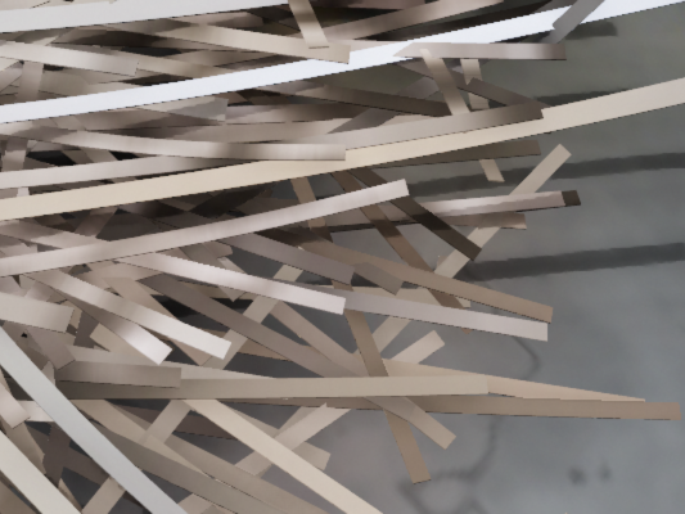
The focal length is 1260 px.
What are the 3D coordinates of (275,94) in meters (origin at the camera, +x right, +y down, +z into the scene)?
(-0.029, -0.071, 0.547)

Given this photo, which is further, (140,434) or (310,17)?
(310,17)

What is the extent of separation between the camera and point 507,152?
56.2 cm

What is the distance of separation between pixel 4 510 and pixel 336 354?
5.51 inches

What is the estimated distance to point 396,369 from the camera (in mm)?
496

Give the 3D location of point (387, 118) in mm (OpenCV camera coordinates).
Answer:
(18, -54, 495)

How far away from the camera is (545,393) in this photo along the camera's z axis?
0.505 metres

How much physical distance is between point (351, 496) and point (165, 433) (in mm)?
69

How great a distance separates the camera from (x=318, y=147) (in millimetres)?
457

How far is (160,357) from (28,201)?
0.228 ft

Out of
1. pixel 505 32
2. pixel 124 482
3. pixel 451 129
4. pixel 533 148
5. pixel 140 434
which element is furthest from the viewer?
pixel 533 148

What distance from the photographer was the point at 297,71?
1.578 feet

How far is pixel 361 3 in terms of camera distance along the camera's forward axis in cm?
50.9

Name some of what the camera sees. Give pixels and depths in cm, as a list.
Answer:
- flat strips (66, 174): 45.0 cm

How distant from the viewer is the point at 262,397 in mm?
453

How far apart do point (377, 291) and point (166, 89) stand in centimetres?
11.8

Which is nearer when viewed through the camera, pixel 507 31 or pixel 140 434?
pixel 140 434

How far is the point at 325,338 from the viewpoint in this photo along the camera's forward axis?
48.8cm
